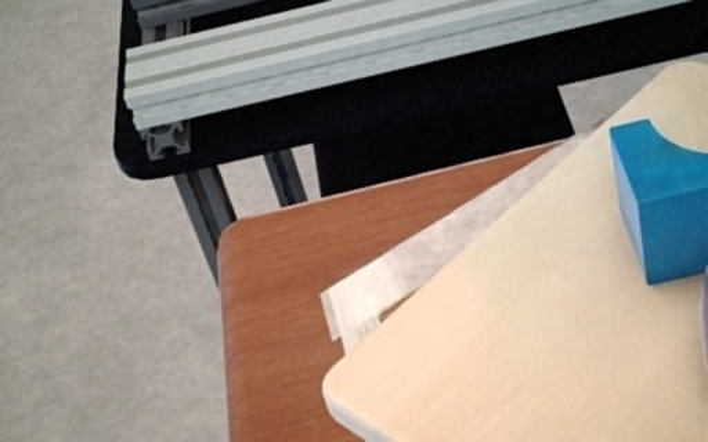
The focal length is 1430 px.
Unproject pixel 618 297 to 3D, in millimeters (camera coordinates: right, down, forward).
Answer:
(64, 19, 349)

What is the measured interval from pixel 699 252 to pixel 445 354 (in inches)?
2.57

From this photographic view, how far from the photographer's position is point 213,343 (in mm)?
1481

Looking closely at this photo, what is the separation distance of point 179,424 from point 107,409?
8.6 cm

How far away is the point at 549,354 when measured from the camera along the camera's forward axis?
1.117ft

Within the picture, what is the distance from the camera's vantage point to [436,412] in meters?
0.335

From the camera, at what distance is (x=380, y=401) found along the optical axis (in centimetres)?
34.1

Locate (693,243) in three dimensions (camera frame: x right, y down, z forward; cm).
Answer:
(8.0, 0.5, 34.0)

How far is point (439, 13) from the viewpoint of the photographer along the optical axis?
2.069 feet

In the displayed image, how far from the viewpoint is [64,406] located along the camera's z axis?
1461mm

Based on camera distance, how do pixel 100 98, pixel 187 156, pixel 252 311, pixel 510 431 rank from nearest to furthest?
pixel 510 431 → pixel 252 311 → pixel 187 156 → pixel 100 98

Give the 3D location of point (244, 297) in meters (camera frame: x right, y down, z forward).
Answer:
(-0.041, 0.028, 0.531)

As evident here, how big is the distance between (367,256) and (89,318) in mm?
1063

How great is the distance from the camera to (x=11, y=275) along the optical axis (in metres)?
1.633

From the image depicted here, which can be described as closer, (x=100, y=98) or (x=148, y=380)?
(x=148, y=380)

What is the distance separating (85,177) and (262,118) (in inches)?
43.67

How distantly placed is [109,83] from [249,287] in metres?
1.389

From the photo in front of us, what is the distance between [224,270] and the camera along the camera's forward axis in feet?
1.797

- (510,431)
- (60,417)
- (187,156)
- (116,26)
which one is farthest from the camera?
(116,26)

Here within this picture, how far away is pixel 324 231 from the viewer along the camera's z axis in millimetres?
548

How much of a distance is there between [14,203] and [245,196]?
0.298 meters

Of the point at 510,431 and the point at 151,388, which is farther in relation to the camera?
the point at 151,388

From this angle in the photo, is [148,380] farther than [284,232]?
Yes
